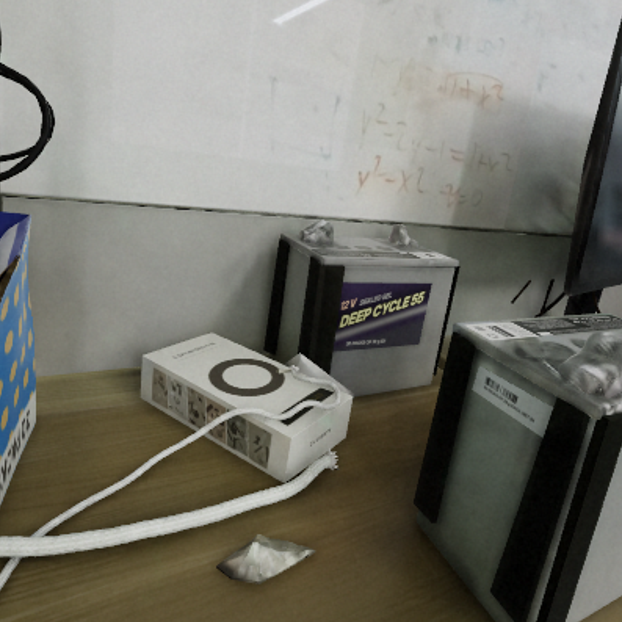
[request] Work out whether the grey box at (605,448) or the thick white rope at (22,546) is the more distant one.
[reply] thick white rope
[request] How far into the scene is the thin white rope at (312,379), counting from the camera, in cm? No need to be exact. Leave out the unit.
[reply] 56
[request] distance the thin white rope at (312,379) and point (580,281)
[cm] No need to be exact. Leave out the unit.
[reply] 38
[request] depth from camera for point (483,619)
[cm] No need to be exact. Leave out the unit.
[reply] 37
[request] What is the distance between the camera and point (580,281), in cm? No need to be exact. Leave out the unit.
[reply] 59
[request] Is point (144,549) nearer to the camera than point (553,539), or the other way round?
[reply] point (553,539)
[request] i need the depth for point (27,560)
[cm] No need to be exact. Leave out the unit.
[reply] 39
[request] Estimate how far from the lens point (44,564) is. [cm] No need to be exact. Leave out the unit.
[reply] 39
